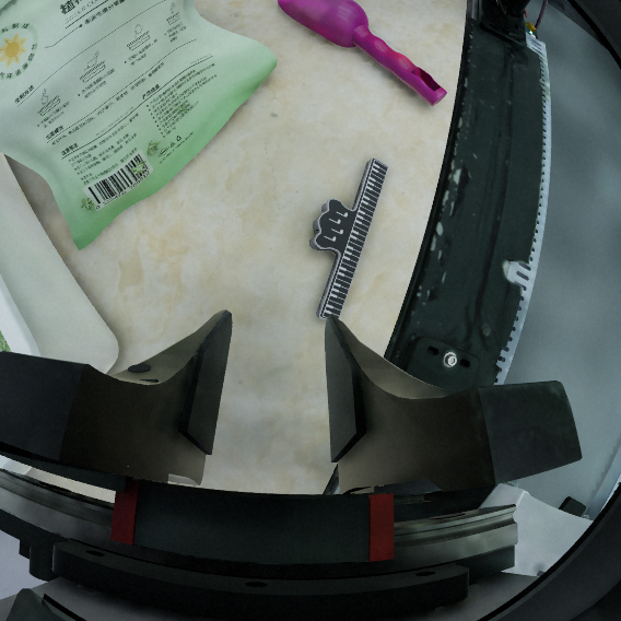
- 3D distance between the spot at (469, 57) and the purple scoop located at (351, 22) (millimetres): 154
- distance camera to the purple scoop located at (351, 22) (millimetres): 231
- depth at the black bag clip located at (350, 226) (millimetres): 258
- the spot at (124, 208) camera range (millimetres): 260
